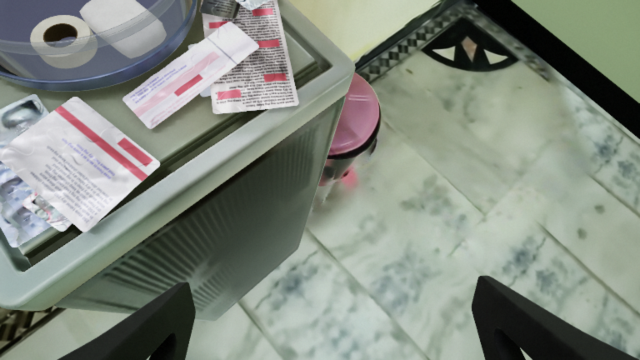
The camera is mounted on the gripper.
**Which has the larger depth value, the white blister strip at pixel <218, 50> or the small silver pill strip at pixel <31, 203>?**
the white blister strip

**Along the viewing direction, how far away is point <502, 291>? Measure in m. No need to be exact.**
approx. 0.09 m

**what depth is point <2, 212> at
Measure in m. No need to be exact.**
approx. 0.25 m

